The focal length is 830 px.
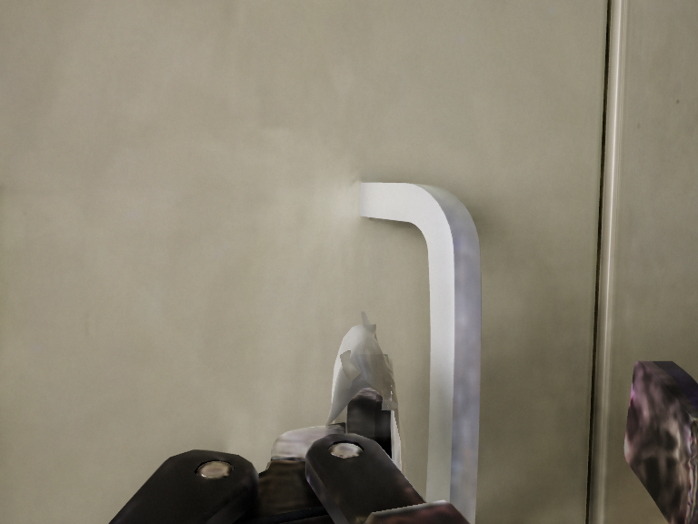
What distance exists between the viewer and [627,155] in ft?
0.844

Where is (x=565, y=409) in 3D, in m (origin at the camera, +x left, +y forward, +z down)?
(-0.065, 0.249, 0.044)

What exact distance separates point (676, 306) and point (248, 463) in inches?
8.22

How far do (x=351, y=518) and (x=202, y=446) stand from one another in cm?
7.3

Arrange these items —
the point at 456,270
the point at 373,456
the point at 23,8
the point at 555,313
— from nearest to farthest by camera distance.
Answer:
the point at 373,456, the point at 23,8, the point at 456,270, the point at 555,313

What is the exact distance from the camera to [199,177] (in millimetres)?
166

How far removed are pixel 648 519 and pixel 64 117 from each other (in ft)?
0.748

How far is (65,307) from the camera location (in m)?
0.150

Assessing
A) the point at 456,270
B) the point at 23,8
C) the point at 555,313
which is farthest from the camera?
the point at 555,313

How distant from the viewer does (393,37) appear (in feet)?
0.647

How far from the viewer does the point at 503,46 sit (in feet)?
0.729

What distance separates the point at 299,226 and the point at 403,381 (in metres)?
0.050

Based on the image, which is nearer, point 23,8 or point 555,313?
point 23,8

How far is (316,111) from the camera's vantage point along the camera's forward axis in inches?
7.23

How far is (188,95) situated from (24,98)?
0.032 meters

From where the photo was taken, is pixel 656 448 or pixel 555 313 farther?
pixel 555 313

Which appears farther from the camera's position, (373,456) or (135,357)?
(135,357)

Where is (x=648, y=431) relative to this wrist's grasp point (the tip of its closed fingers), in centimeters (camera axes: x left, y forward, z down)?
(-2.5, -1.8, 0.8)

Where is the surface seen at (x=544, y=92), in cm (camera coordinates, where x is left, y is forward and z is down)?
(-5.6, 23.4, -4.8)

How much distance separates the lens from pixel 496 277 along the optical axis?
0.739 feet

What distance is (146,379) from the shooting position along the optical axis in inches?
6.32

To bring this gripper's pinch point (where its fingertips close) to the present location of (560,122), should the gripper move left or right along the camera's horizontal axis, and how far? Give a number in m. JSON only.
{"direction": "right", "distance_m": 0.030}

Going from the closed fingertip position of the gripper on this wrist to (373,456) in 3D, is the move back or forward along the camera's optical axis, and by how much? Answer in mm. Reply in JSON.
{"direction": "back", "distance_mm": 57}

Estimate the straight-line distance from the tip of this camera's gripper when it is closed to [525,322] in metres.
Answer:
0.063

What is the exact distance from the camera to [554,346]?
243 mm

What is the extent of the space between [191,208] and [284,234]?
2.3 centimetres

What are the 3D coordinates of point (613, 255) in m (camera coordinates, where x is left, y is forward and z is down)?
(-0.082, 0.255, -0.002)
